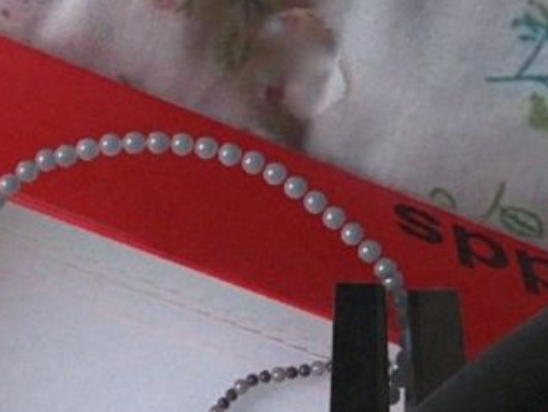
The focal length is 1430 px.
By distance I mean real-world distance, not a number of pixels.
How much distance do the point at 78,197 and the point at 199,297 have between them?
1.49 inches

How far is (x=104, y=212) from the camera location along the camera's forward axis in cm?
24.0

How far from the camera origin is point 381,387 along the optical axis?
0.531ft

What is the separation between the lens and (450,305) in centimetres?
17.8

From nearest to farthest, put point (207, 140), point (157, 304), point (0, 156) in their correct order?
point (207, 140) → point (0, 156) → point (157, 304)

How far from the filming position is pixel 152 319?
0.271 meters

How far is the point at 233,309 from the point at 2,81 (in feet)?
0.197

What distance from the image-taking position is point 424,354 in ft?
0.553

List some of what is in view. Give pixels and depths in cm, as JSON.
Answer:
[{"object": "thin seed bead bracelet", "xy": [230, 397], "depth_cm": 27.4}]

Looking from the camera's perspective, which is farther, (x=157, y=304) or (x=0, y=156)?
(x=157, y=304)

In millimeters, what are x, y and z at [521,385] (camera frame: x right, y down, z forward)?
(12, 9, 70)

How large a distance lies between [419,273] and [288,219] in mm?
27

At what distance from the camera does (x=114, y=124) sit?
0.270 meters

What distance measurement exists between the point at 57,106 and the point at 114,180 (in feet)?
0.081

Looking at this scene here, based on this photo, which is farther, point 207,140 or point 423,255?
point 423,255

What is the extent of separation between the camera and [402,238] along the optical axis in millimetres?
278

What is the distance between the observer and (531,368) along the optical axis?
0.069m

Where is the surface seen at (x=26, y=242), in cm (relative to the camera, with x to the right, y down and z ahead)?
(-4.5, 0.6, 26.4)
